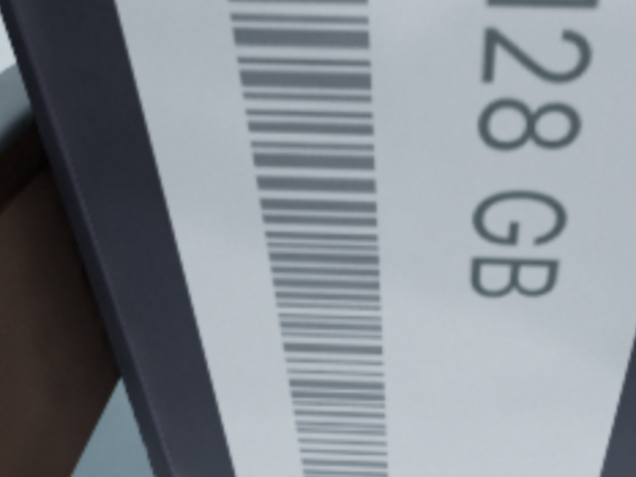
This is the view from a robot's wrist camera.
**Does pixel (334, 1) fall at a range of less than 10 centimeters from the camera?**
yes

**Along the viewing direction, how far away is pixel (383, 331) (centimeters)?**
That's 7.5 centimeters.

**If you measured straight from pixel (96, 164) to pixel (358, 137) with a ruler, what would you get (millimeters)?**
approx 14 millimeters

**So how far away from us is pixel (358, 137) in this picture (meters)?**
The camera is 0.061 meters from pixel (358, 137).

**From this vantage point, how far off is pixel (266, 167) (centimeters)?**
Maybe 6.4 centimeters.

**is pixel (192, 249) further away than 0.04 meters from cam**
yes

